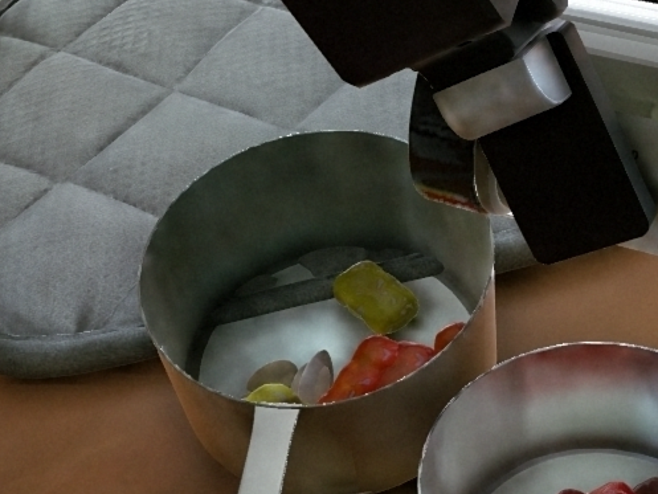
1. what's the real distance the olive jelly sweet at pixel x=366, y=288 to point x=23, y=409
I need it in centimetres. Tell me briefly.
About 9.9 centimetres apart.
2. what's the real distance point x=546, y=301 to point x=115, y=121
I need it in centimetres. Tell me briefly.
About 15.7 centimetres apart.
3. what's the real distance point x=84, y=380 to point x=546, y=72
I need it in centimetres. Tell me briefly.
About 19.3 centimetres apart.
4. what's the real distance point x=168, y=105 to point x=175, y=23
I need it in centimetres. Tell me briefly.
About 4.6 centimetres apart.
5. Determine whether point x=115, y=121 is located at a distance greater than 19 centimetres from the camera.
yep
6. is point x=546, y=301 nearer to camera compared to point x=175, y=23
yep
7. Work out how far point x=168, y=105 is from the camera's viewpoint. I need it in centimetres. Tell me briefly.
Depth: 41.9 centimetres.
8. distance from camera to the olive jelly sweet at pixel x=366, y=288 (centimetres)? Tell me briefly.
33.4 centimetres.
